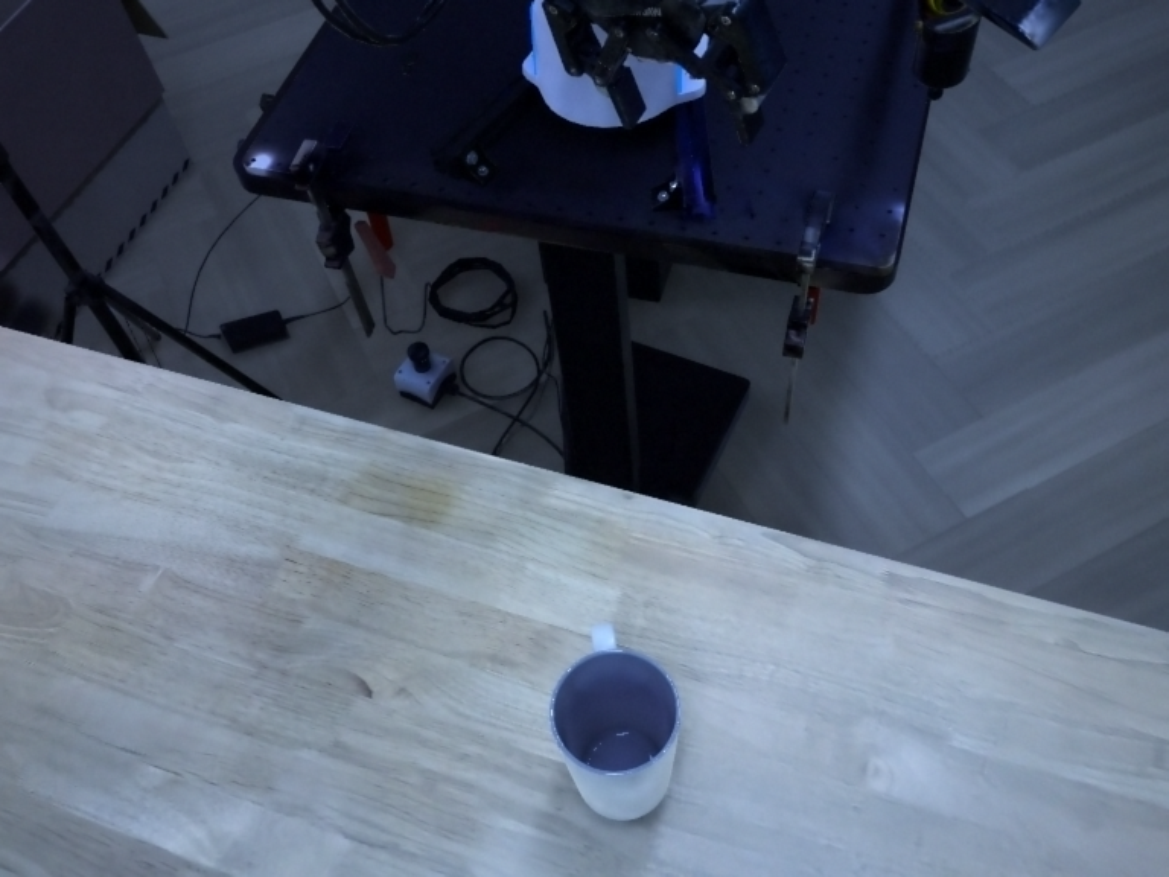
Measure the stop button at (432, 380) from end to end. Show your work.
Physical size: about 10.2 cm
Edge pixels: (401, 363), (455, 392)
Apparent size = sqrt((455 - 401)^2 + (392 - 363)^2) = 61 px
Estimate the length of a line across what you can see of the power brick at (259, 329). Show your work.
Physical size: about 10.5 cm
Edge pixels: (227, 339), (284, 323)
Apparent size = sqrt((284 - 227)^2 + (339 - 323)^2) = 59 px
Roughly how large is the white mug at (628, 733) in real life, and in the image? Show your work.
Physical size: about 9.1 cm
Edge pixels: (555, 688), (673, 761)
Apparent size = sqrt((673 - 555)^2 + (761 - 688)^2) = 139 px
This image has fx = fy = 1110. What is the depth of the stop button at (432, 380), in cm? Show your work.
Depth = focal length * physical size / apparent size = 1110 * 10.2 / 61 = 185.6 cm
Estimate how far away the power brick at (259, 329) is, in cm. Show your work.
Depth = focal length * physical size / apparent size = 1110 * 10.5 / 59 = 197.5 cm
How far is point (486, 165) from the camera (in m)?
1.089
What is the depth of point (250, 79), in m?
2.456
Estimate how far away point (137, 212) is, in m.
2.176
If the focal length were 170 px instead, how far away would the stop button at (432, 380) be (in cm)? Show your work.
Depth = focal length * physical size / apparent size = 170 * 10.2 / 61 = 28.4 cm
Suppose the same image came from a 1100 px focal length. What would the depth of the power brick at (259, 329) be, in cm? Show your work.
Depth = focal length * physical size / apparent size = 1100 * 10.5 / 59 = 195.8 cm
